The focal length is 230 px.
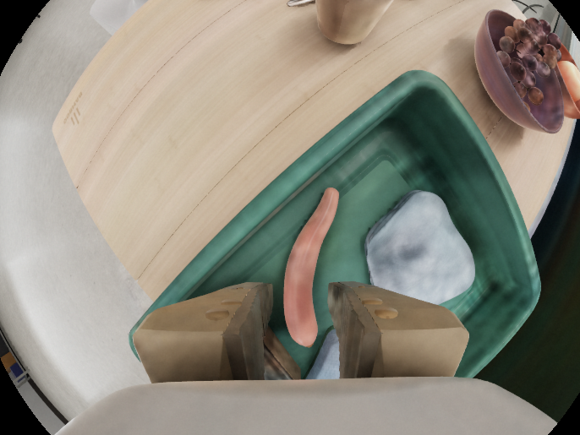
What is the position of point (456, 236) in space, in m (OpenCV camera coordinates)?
(0.148, 0.017, 0.164)

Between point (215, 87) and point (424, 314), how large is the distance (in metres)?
0.230

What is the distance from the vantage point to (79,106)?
0.629 feet

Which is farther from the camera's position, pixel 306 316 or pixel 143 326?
pixel 306 316

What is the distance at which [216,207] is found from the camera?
199 mm

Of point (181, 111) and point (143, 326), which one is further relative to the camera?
point (181, 111)

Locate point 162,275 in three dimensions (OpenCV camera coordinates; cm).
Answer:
(-13.5, 6.1, 21.0)

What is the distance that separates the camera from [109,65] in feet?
0.605

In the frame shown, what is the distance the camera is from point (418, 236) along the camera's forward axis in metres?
0.177

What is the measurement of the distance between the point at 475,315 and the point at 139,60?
0.493 meters

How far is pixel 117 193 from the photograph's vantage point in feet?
0.664

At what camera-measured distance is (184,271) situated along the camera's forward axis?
0.426ft

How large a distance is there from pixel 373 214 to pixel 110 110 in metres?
0.314

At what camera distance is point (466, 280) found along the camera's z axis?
17.0 centimetres

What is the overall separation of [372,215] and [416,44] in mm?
200

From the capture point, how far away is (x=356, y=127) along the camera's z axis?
0.115 m
